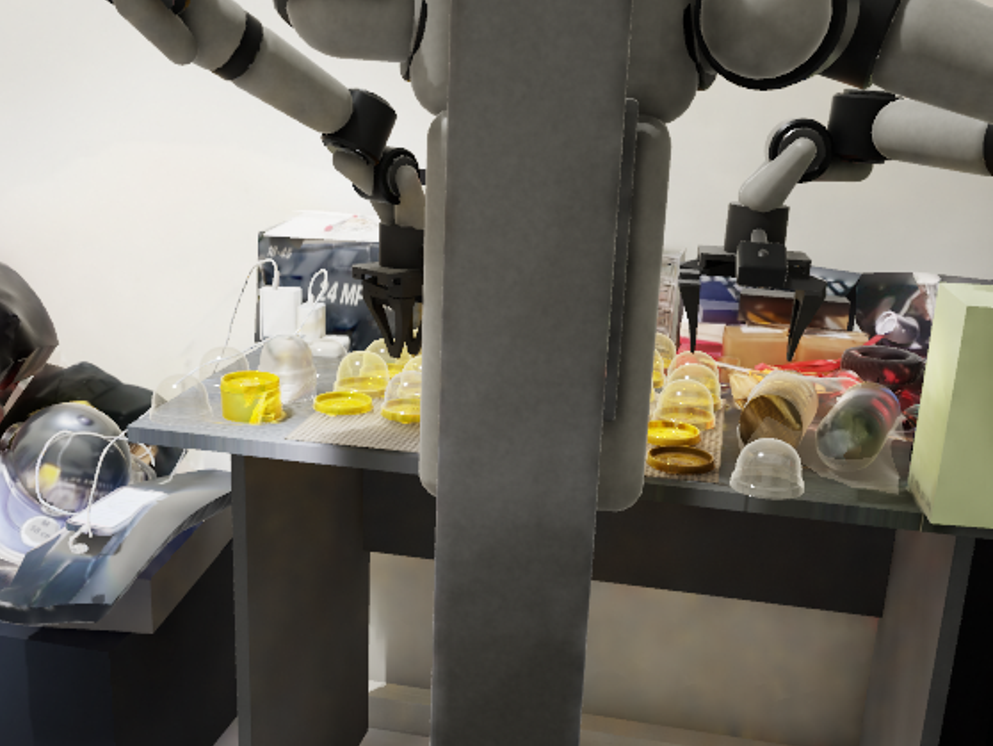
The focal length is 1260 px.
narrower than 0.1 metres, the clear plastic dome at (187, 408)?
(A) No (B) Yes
(B) Yes

